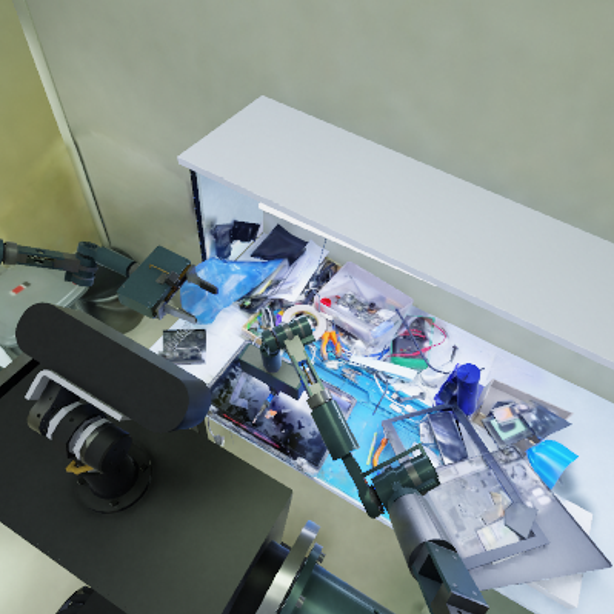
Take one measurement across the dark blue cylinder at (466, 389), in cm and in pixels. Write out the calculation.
Physical size ~ 8.6 cm
Opposite edges: (445, 381), (479, 394)
Size in the image = sqrt((479 - 445)**2 + (394 - 381)**2) = 36 px
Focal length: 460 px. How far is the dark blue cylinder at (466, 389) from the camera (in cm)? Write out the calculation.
Distance = focal length * physical size / size in the image = 460 * 8.6 / 36 = 109.9 cm
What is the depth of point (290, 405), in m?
1.145
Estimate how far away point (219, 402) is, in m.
1.126
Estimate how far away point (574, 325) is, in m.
0.825
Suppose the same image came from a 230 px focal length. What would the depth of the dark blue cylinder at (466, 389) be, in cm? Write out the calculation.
Distance = focal length * physical size / size in the image = 230 * 8.6 / 36 = 54.9 cm
